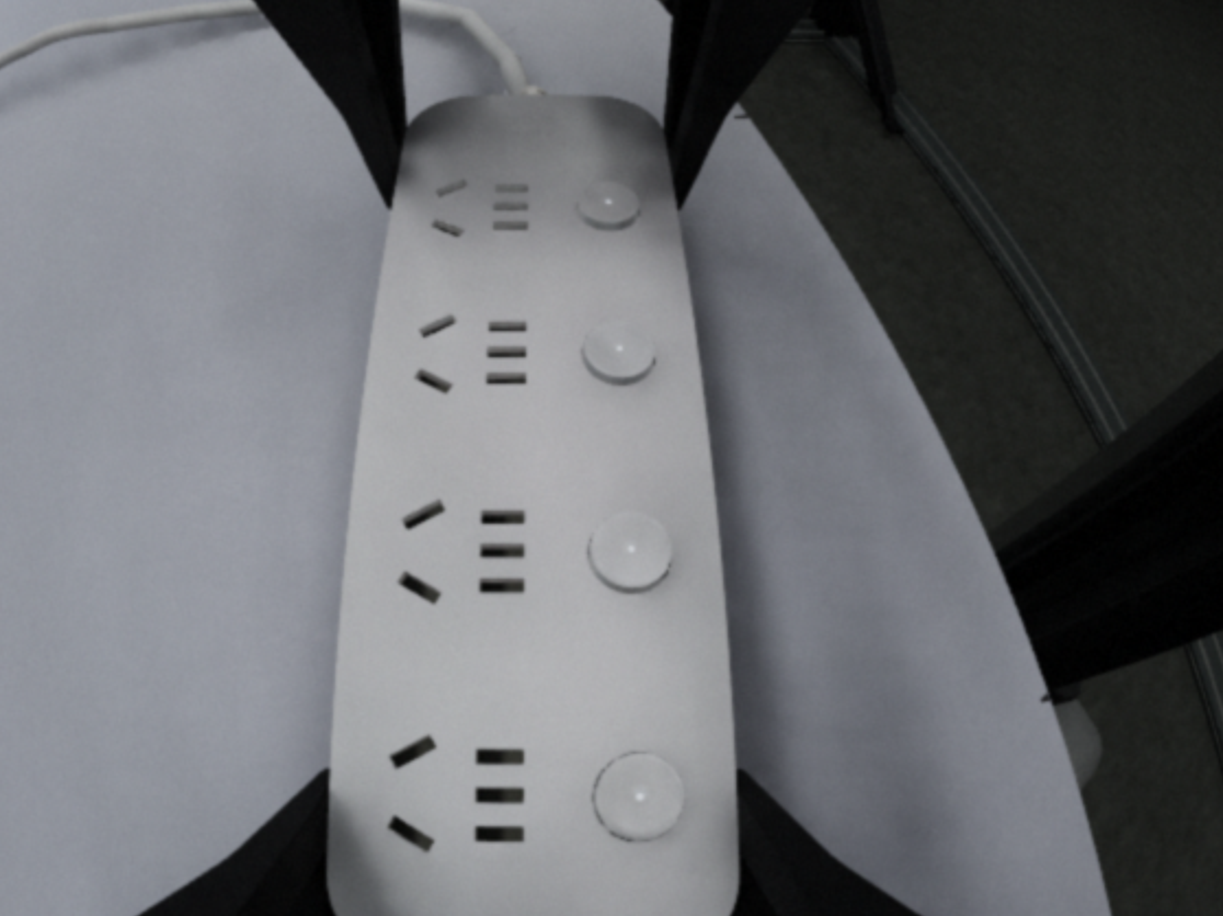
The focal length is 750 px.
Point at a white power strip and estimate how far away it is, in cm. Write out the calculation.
Position in the image: (483, 630)
Edges: (346, 550), (720, 550)
Size in pixels = 720 − 346 = 374 px
Actual size ≈ 6.7 cm
Distance = focal length × actual size ÷ size in pixels = 750 × 6.7 ÷ 374 = 13.4 cm
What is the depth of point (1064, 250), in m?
1.059
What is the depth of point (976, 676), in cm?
15.5
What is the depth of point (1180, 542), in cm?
25.8
